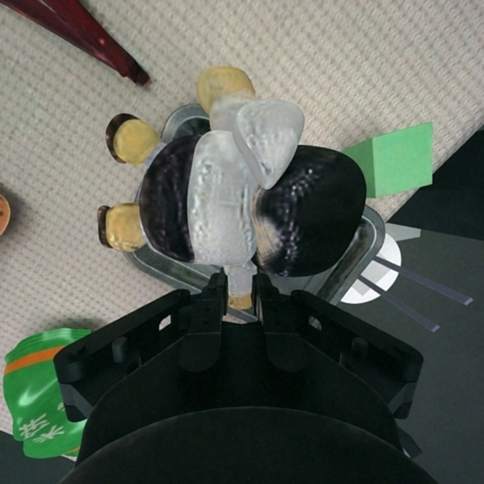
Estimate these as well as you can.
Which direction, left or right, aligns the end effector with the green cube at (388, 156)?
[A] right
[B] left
A
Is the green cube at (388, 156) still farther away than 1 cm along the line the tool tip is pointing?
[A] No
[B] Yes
B
